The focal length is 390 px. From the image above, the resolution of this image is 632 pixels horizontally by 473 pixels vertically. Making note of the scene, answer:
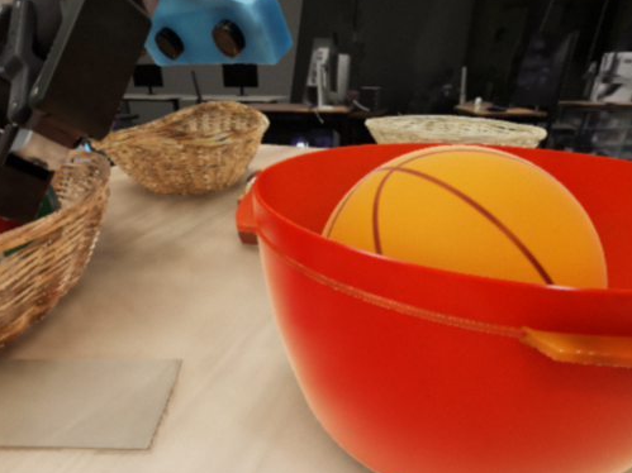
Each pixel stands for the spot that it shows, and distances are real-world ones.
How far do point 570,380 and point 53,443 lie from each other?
14.6 cm

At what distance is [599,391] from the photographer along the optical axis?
67mm

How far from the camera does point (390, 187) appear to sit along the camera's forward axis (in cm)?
11.3

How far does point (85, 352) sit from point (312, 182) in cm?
12.4

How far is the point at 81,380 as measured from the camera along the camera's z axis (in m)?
0.148

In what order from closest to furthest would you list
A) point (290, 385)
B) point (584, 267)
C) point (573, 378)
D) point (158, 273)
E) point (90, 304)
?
point (573, 378) → point (584, 267) → point (290, 385) → point (90, 304) → point (158, 273)

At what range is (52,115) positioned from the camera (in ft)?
0.494

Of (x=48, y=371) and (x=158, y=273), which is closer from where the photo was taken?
(x=48, y=371)

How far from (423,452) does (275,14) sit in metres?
0.240

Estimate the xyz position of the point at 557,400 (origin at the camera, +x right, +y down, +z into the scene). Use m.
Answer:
(0.042, 0.029, 0.069)

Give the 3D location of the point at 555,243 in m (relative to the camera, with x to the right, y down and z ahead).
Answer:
(0.057, 0.002, 0.098)

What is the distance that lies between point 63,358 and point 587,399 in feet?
0.600

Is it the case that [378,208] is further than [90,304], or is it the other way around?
[90,304]

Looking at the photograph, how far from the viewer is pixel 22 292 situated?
150mm

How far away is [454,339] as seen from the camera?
68 mm

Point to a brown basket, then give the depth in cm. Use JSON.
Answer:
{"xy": [41, 280], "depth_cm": 16.2}

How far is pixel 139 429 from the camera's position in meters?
0.126

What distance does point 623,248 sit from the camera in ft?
0.488
